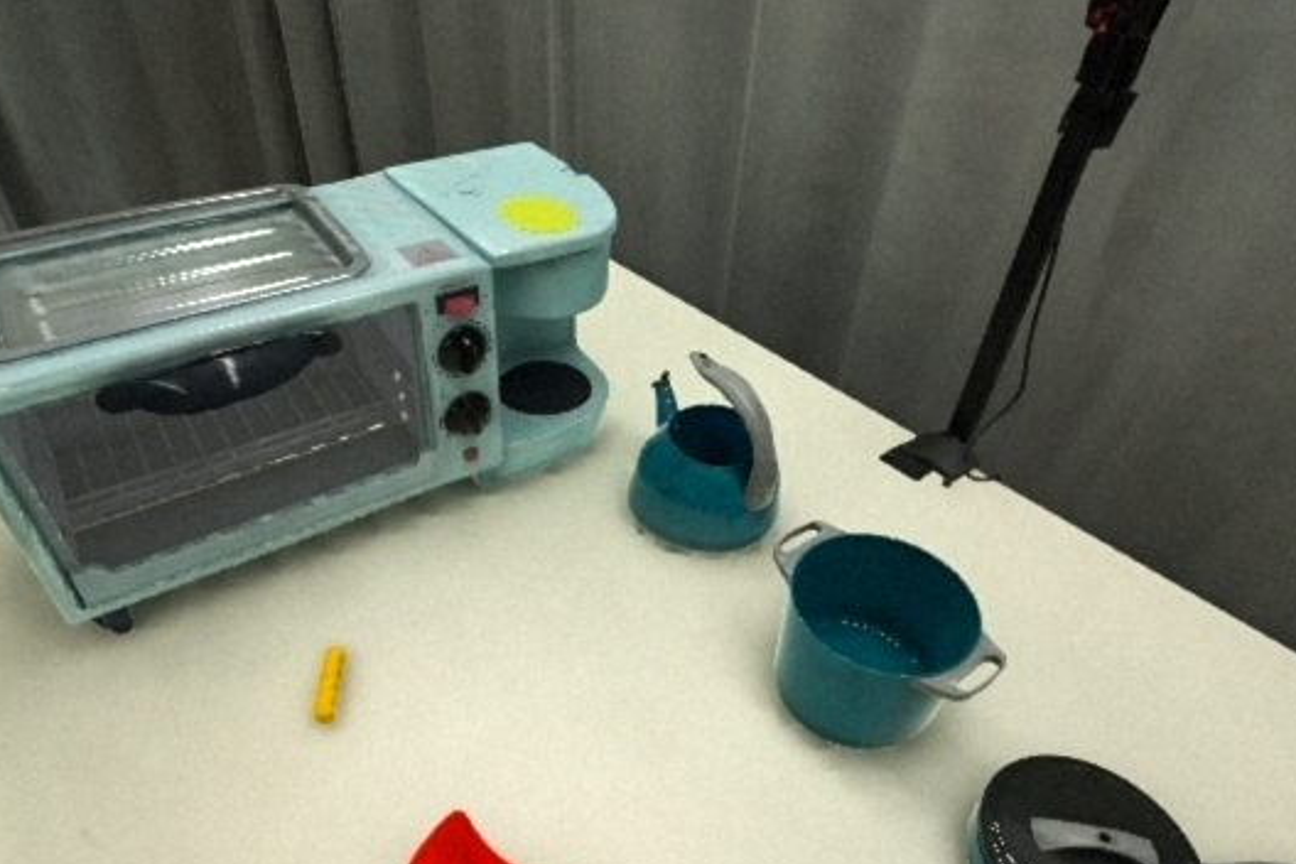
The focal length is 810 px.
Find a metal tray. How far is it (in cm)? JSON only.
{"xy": [224, 261], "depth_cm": 54.1}
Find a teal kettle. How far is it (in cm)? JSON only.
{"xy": [720, 460], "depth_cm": 70.9}
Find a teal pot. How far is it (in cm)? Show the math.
Position in the image: (906, 607)
Edges: (889, 538), (889, 745)
Span in pixels = 745 - 538 = 207 px
Real span ≈ 13.0 cm
Distance from the camera = focal length · real span / span in pixels = 810 · 13.0 / 207 = 50.9 cm
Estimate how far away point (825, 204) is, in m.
0.978
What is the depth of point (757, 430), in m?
0.566
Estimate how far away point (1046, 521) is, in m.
0.669
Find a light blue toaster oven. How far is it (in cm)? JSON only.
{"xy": [273, 406], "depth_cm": 51.4}
